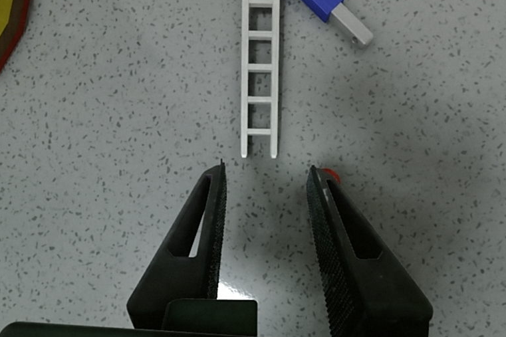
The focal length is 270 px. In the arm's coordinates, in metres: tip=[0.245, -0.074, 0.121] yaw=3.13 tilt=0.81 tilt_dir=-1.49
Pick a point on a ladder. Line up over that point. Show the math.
Ladder: pixel (273, 148)
Where the gripper would land: (269, 189)
Gap right in the image ≈ 0.003 m
Gap up in the image ≈ 0.023 m
Image right, in the arm's axes = (cos(yaw), sin(yaw)) = (cos(3.13), sin(3.13)) = (-1.000, 0.012)
Image up, in the arm's axes = (-sin(yaw), cos(yaw)) = (-0.012, -1.000)
Move = gap right · image right + gap up · image up = 0.003 · (-1.000, 0.012) + 0.023 · (-0.012, -1.000) = (-0.003, -0.023) m
Goal = tip + move = (0.245, -0.074) + (-0.003, -0.023) = (0.242, -0.097) m
Distance to move = √((-0.003)² + (-0.023)²) = 0.023 m
Lined up before moving (within 0.02 m)? 0.023 ≥ 0.02, so no
